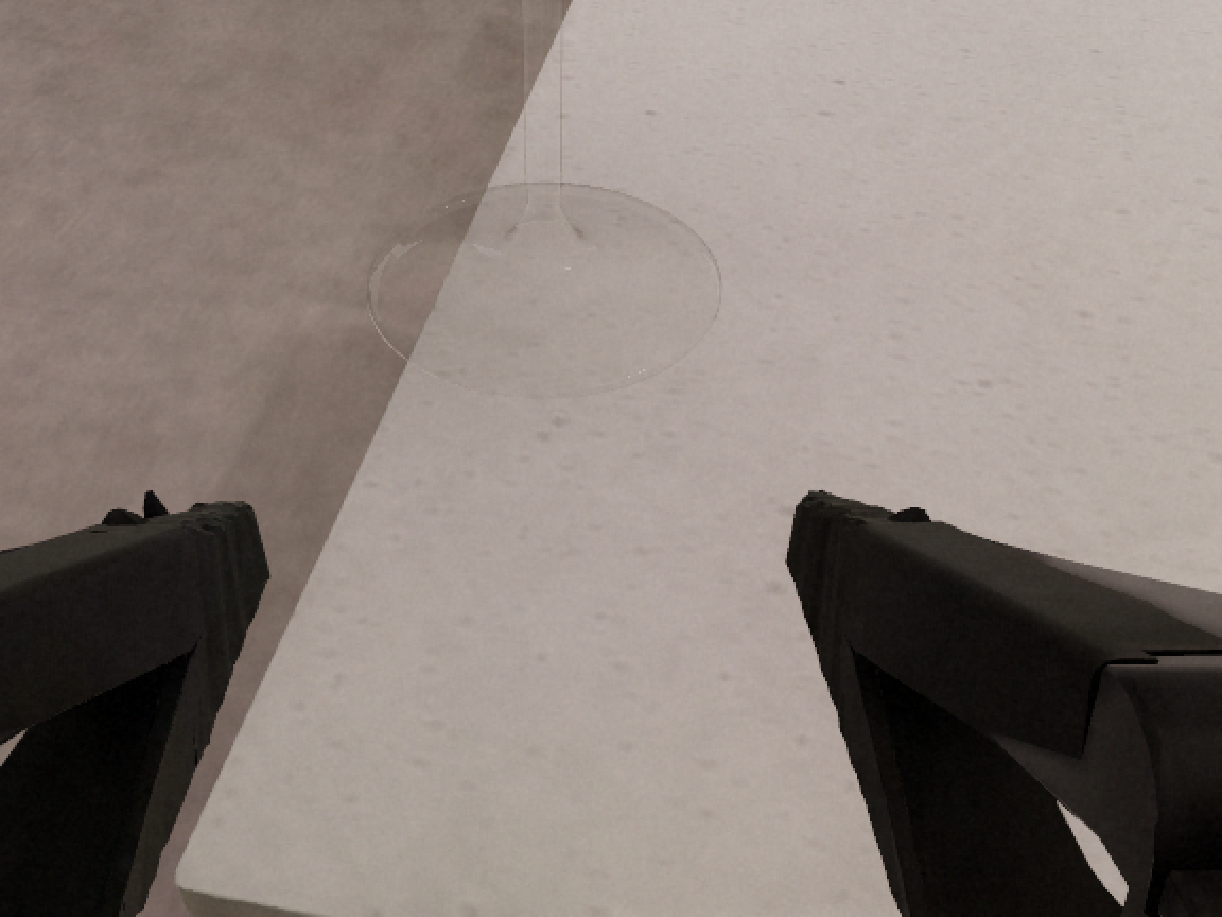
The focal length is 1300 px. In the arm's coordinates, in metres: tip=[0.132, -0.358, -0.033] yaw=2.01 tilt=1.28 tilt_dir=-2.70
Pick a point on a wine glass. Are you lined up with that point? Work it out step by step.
Wine glass: at (554, 264)
Spot straight below the gripper: (534, 806)
Error right in the picture: about 0.002 m
Error up in the picture: about 0.122 m
Picture right, in the arm's axes = (cos(yaw), sin(yaw)) = (cos(2.01), sin(2.01)) = (-0.425, 0.905)
Picture up, in the arm's axes = (-sin(yaw), cos(yaw)) = (-0.905, -0.425)
Move = error right * picture right + error up * picture up = 0.002 * (-0.425, 0.905) + 0.122 * (-0.905, -0.425) = (-0.111, -0.050) m
Goal = tip + move = (0.132, -0.358) + (-0.111, -0.050) = (0.021, -0.408) m
Distance to move = sqrt((-0.111)^2 + (-0.050)^2) = 0.122 m
Lined up (within 0.02 m)? 0.122 >= 0.02, so no
